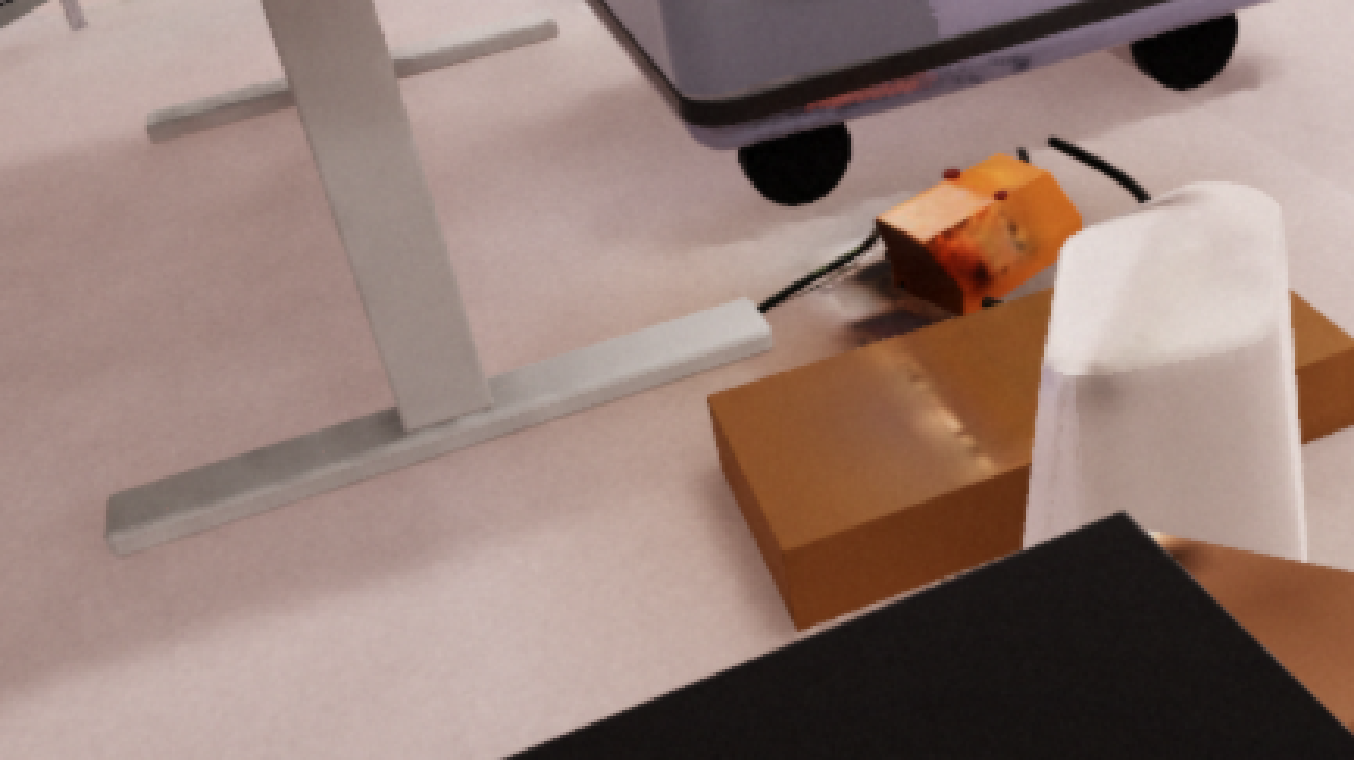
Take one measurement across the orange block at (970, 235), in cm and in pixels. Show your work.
Real size ≈ 18.8 cm
Endpoints: (894, 286), (1056, 178)
Size in the image = sqrt((1056 - 894)^2 + (286 - 178)^2) = 195 px
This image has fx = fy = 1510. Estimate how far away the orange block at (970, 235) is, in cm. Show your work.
Depth = focal length * real size / size in the image = 1510 * 18.8 / 195 = 145.6 cm
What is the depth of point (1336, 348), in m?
1.135
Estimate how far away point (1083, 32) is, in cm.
158.3
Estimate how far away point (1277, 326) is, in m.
0.897
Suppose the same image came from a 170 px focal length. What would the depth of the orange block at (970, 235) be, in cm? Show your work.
Depth = focal length * real size / size in the image = 170 * 18.8 / 195 = 16.4 cm
